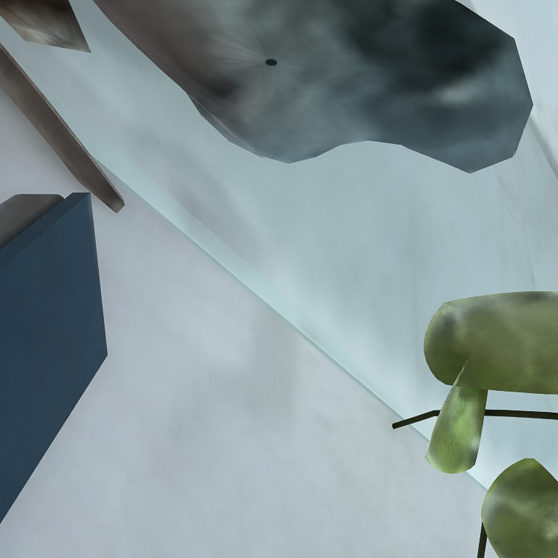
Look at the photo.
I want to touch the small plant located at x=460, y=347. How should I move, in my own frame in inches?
right: 1.0 inches, then down: 2.0 inches, then forward: 3.6 inches
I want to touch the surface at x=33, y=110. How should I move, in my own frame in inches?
left: 2.1 inches, then up: 0.5 inches, then forward: 1.9 inches
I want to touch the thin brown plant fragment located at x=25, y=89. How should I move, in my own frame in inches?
left: 2.1 inches, then up: 0.6 inches, then forward: 1.8 inches
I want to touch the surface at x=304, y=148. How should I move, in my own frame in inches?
left: 0.3 inches, then up: 0.2 inches, then forward: 1.9 inches
